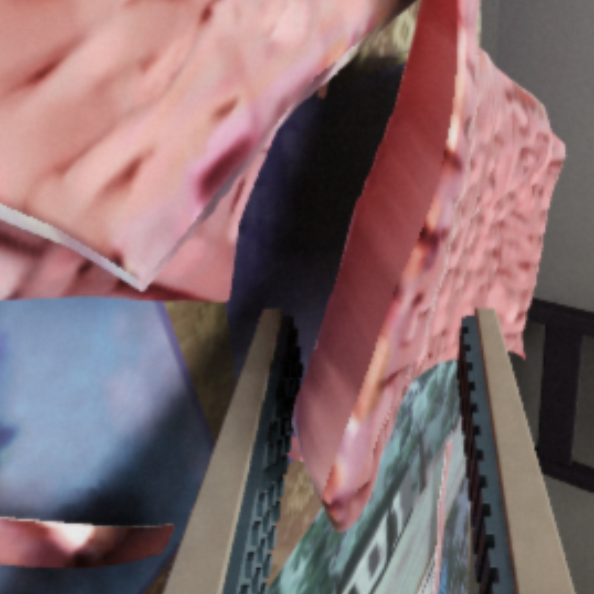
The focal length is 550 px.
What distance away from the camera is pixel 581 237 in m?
1.019

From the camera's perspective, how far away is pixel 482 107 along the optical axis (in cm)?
13.6

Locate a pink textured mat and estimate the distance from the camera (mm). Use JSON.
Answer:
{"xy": [486, 164], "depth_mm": 155}

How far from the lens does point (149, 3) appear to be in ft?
0.176

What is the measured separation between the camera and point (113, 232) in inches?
2.38

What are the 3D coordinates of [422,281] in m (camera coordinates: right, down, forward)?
(0.021, -0.003, 0.087)

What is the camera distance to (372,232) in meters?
0.091

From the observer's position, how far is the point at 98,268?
0.081m

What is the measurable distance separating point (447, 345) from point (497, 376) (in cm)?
6.7

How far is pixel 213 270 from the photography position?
0.323ft

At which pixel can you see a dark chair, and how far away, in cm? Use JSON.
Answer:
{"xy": [561, 374], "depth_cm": 106.0}

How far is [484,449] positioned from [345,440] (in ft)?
0.081

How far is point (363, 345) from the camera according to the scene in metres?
0.092

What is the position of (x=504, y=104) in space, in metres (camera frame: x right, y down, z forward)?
(0.067, -0.061, 0.159)
